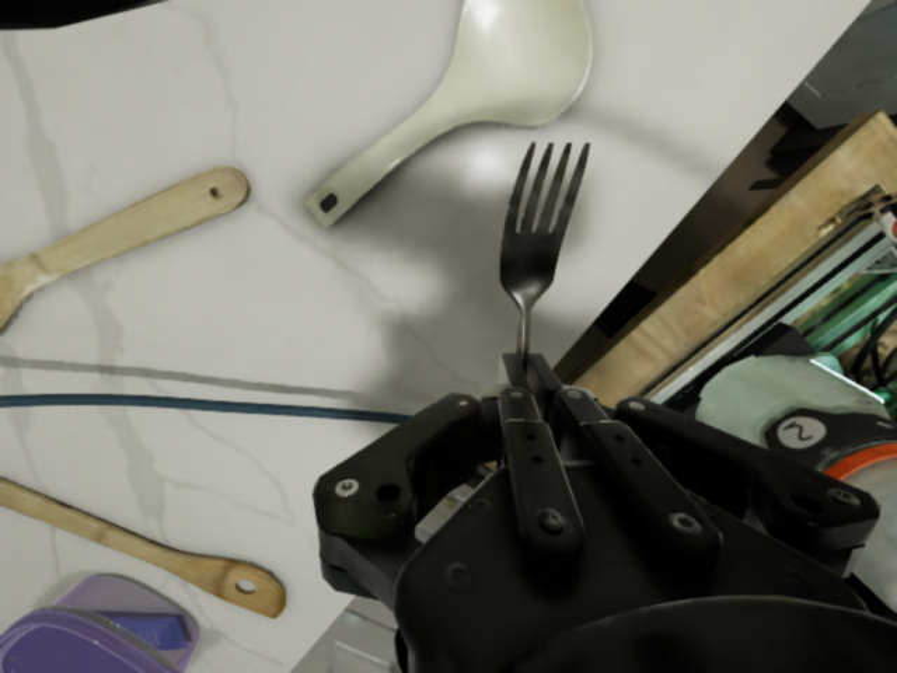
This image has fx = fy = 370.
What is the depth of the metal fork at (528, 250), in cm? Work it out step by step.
True size ~ 2.4 cm
Edge pixels: (501, 243), (557, 259)
Size in pixels = sqrt((557 - 501)**2 + (259 - 243)**2) = 58 px
Distance from the camera = focal length * true size / size in pixels = 370 * 2.4 / 58 = 15.3 cm
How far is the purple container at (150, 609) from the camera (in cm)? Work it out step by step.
True size ~ 13.4 cm
Edge pixels: (68, 589), (198, 642)
Size in pixels = sqrt((198 - 68)**2 + (642 - 589)**2) = 140 px
Distance from the camera = focal length * true size / size in pixels = 370 * 13.4 / 140 = 35.4 cm
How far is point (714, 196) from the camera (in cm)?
108.3
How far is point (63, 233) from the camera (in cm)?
26.3
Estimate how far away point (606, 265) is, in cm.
26.0
